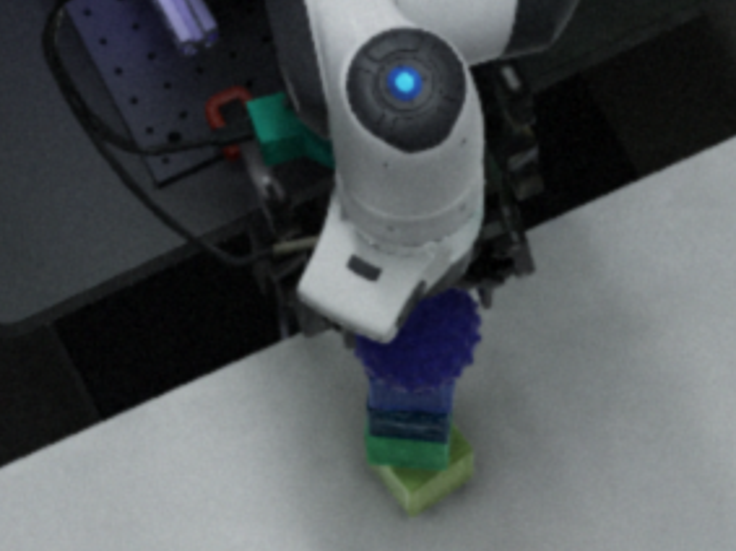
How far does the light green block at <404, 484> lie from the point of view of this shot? 2.82 m from the camera.
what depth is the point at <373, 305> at Roughly 2.43 m.
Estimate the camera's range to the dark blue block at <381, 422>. About 2.76 m from the camera.
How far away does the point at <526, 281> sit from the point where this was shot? About 2.94 m.
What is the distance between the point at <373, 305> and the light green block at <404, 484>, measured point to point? About 0.42 m apart.
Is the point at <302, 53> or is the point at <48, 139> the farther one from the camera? The point at <48, 139> lies farther out.
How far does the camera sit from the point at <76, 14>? Roughly 2.89 m from the viewpoint.
